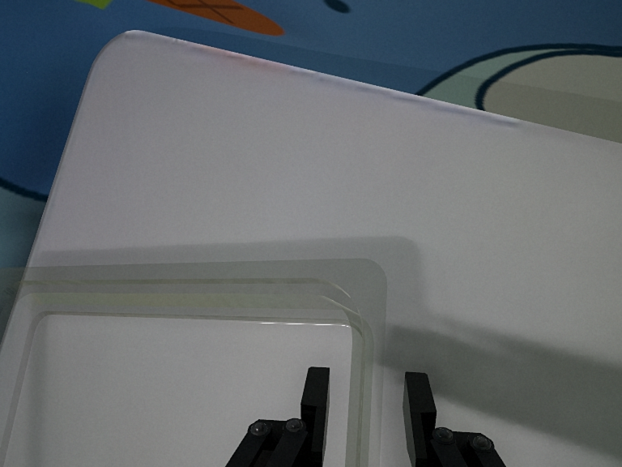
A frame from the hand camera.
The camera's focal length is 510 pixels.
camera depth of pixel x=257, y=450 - 14.0 cm.
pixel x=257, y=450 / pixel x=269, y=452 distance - 0.6 cm.
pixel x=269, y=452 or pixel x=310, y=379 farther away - Pixel x=310, y=379.
